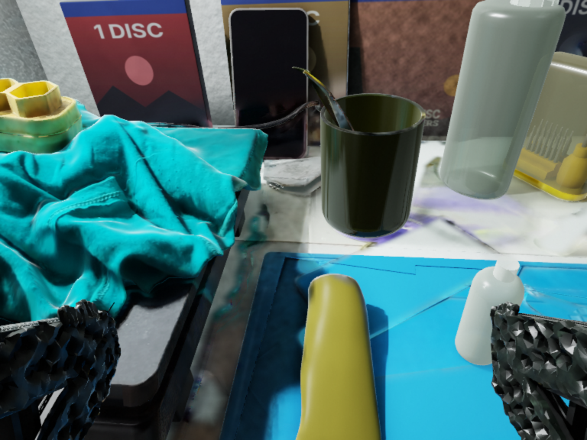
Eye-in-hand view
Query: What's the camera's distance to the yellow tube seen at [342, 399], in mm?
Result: Somewhere near 221 mm.
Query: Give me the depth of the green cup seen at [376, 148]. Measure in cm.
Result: The depth is 29.3 cm.
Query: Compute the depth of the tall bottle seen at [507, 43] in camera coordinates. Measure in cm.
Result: Approximately 30.5 cm.
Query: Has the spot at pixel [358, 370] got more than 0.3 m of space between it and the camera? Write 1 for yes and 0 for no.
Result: 0
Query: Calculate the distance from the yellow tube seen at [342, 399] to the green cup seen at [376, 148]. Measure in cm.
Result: It comes to 17.1 cm.
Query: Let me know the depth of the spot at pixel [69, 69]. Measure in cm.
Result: The camera is 54.8 cm from the spot at pixel [69, 69].
